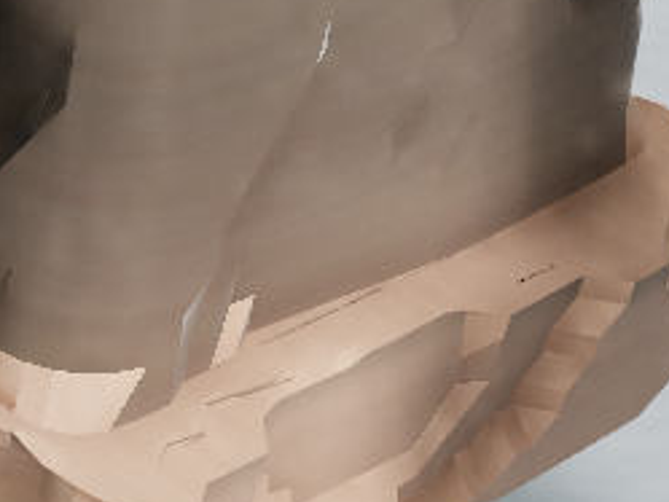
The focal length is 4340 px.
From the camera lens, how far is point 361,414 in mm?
299

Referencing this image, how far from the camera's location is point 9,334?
0.283 metres

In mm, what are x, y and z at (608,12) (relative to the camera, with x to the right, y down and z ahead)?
(19, -17, 308)

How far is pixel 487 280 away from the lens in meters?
0.305

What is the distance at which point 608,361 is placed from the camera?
312mm

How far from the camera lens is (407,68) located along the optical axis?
11.45 inches

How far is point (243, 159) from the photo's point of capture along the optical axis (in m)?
0.281

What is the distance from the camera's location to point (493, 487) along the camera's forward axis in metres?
0.310

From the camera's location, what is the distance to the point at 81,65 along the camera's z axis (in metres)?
0.272

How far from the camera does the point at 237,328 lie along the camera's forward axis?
0.961 ft
